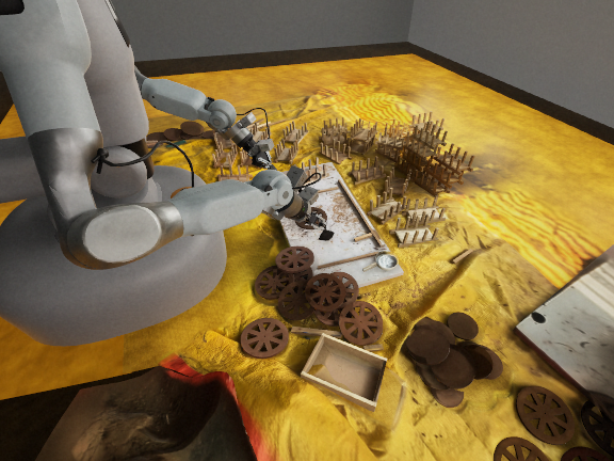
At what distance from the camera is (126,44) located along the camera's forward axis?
2.343ft

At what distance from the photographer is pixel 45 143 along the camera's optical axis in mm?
484

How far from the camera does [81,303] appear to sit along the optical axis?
0.80 m

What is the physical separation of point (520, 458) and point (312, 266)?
0.75 meters

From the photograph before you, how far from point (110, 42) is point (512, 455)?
48.01 inches

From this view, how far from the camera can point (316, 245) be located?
1182mm

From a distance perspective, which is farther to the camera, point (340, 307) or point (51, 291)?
point (340, 307)

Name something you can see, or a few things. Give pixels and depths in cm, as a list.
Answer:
- white work board (339, 217): 129.5 cm
- loose brown disc (463, 363): 82.7 cm
- small brown disc (466, 329): 92.2 cm
- single brown wheel (262, 337): 92.9 cm
- open wooden box (358, 369): 85.9 cm

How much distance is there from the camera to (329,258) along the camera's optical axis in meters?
1.13

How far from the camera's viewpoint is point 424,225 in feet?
4.03

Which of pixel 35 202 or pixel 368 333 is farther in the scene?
pixel 35 202

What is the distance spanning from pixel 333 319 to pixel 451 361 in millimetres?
350

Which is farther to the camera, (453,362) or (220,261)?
(220,261)

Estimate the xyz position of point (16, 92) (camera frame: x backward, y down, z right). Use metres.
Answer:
(-0.480, -0.185, -0.386)

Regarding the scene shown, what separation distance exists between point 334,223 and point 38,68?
0.94 meters

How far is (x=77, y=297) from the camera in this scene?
789 mm

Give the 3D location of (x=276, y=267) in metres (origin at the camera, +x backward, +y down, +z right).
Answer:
(-1.113, 0.125, -0.097)

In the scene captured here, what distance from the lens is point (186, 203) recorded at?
1.992 feet
